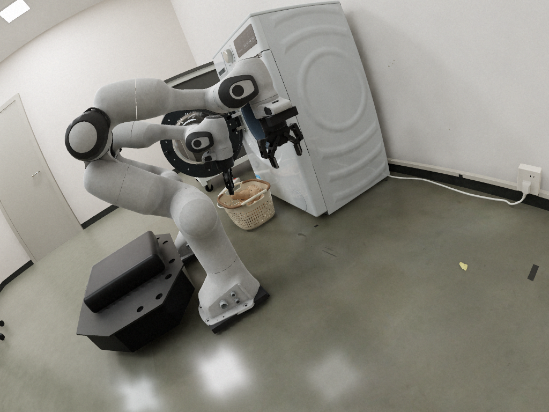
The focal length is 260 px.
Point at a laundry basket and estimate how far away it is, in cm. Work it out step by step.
Location: (265, 218)
Opposite edges: (229, 215), (270, 190)
Size in the image = sqrt((270 - 229)**2 + (215 - 190)**2) = 48 px
Physical size ~ 23.6 cm
Depth = focal length * physical size / size in the image = 260 * 23.6 / 48 = 127.8 cm
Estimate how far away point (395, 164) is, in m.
1.172
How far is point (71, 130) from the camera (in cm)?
42.4
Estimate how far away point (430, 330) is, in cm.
49.0
